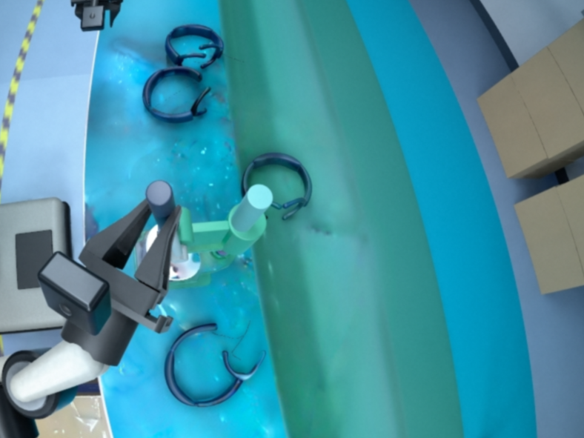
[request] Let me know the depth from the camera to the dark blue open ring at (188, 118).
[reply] Approx. 76.4 cm
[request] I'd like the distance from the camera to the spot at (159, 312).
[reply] Approx. 65.5 cm
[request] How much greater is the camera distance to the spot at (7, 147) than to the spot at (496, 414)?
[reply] Approx. 39.6 cm
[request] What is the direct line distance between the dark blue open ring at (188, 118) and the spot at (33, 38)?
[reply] Approx. 156.9 cm
